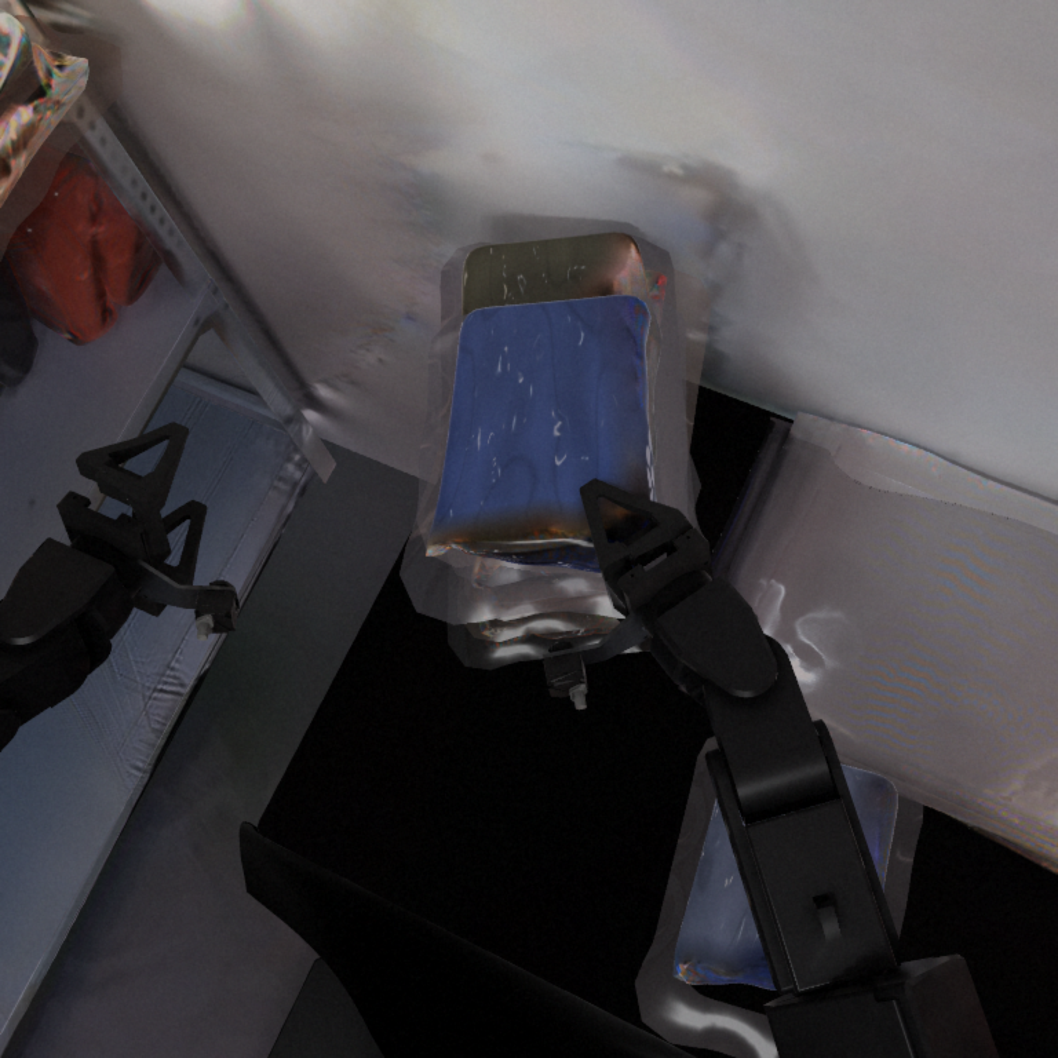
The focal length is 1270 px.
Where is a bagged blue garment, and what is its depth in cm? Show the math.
Position in the image: (565, 400)
Opposite edges: (419, 462), (687, 456)
Span in pixels = sqrt((687 - 419)**2 + (462 - 456)**2) = 268 px
Physical span ~ 20.3 cm
Distance = focal length * physical span / span in pixels = 1270 * 20.3 / 268 = 96.2 cm
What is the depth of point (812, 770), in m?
0.78
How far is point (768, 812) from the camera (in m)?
0.79
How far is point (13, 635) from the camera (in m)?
0.82
